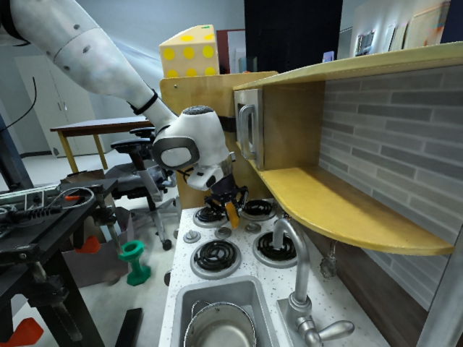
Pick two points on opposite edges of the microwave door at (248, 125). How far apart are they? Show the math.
Actual size ≈ 15.8 cm
Endpoints: (248, 89), (249, 159)
Size in pixels = √((249 - 248)² + (159 - 89)²) = 70 px
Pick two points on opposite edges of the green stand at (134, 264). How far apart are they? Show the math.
Actual size ≈ 24.8 cm
Endpoints: (128, 242), (140, 284)
Size in pixels = √((140 - 128)² + (284 - 242)²) = 44 px
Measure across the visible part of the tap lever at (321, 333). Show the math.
Actual size ≈ 7.5 cm
Endpoints: (301, 334), (352, 333)
Size in pixels = √((352 - 301)² + (334 - 333)²) = 51 px
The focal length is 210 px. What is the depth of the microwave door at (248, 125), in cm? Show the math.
Depth = focal length × actual size / size in pixels = 210 × 15.8 / 70 = 47.4 cm
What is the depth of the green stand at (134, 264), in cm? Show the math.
Depth = focal length × actual size / size in pixels = 210 × 24.8 / 44 = 118.4 cm
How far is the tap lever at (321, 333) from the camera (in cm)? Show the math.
Depth = focal length × actual size / size in pixels = 210 × 7.5 / 51 = 30.9 cm
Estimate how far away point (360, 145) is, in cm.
31.8
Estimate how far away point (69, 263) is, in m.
1.10
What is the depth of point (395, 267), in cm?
28.0
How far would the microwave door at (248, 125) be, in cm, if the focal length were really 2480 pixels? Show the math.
Depth = focal length × actual size / size in pixels = 2480 × 15.8 / 70 = 559.8 cm
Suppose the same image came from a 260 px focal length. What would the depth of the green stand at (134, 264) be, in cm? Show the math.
Depth = focal length × actual size / size in pixels = 260 × 24.8 / 44 = 146.5 cm
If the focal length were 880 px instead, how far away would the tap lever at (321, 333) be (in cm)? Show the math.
Depth = focal length × actual size / size in pixels = 880 × 7.5 / 51 = 129.4 cm
